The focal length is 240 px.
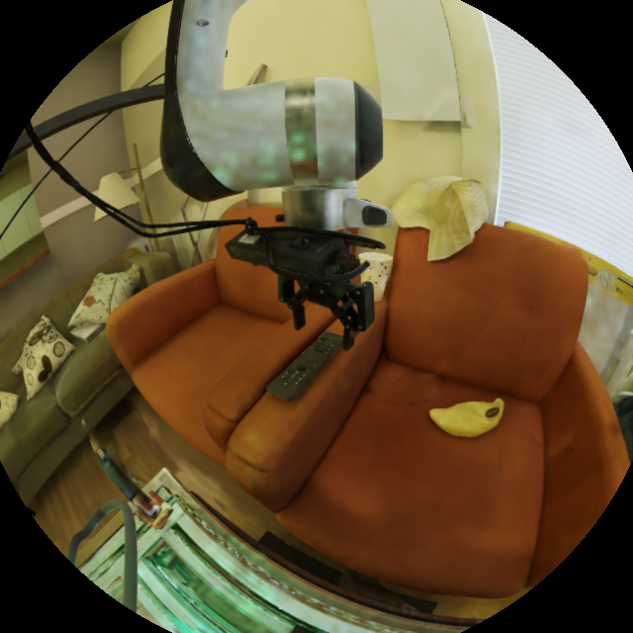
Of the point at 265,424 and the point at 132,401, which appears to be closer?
the point at 265,424

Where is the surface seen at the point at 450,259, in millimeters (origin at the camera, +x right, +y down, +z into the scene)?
(332, -141, 518)

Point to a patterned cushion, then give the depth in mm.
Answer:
[49,345], 743 mm

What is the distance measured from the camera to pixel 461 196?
1.402ft

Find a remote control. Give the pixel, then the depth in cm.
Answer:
(297,372), 36.2 cm

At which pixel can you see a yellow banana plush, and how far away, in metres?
(469, 413), 0.443 metres

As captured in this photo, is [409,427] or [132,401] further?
[132,401]

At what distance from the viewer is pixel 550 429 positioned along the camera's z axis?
0.36 meters

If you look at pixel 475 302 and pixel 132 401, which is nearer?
pixel 475 302

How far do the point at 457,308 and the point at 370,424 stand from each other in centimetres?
35.0

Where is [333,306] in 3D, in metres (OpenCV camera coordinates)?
(0.022, -0.013, 0.303)

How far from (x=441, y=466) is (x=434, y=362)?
28.3cm

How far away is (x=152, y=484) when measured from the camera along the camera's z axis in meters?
0.18

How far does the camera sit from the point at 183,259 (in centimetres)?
142.5

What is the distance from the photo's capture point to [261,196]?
0.89 m

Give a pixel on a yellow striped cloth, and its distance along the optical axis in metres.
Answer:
(446, 210), 0.480 metres

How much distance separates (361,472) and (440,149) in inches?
33.29

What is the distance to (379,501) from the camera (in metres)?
0.35

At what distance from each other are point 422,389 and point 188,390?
65.3 cm

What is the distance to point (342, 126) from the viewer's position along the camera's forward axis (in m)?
0.12

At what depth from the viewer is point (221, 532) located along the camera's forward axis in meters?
0.15
